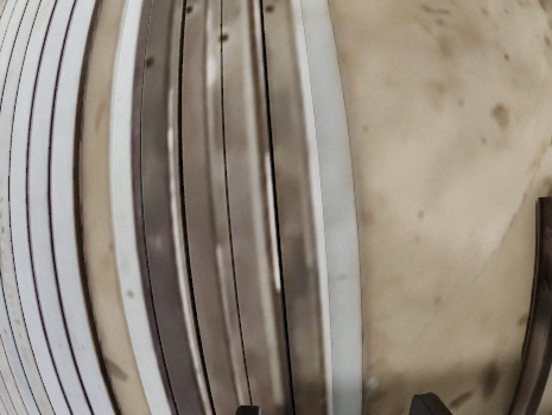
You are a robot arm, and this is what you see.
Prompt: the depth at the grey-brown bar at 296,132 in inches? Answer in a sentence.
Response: The grey-brown bar at 296,132 lies at roughly 5.7 in from the camera.

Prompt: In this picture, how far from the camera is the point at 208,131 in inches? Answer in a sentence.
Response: The z-distance from the camera to the point at 208,131 is 5.8 in.

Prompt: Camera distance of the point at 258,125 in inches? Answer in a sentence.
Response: Measured from the camera, the point at 258,125 is 5.7 in away.

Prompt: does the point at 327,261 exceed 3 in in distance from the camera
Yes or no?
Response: Yes

